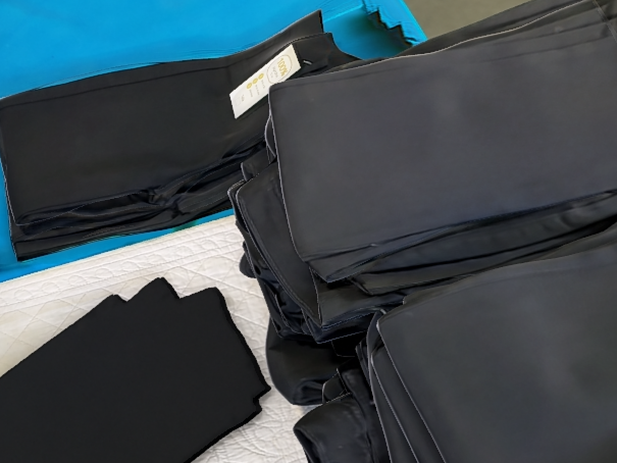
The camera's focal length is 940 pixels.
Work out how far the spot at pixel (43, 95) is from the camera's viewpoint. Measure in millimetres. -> 1187
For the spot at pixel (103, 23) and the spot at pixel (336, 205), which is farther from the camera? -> spot at pixel (103, 23)
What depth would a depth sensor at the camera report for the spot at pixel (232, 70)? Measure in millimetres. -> 1208
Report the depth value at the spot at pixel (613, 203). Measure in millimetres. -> 757
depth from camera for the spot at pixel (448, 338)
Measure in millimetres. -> 665
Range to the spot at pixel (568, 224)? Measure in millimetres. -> 760
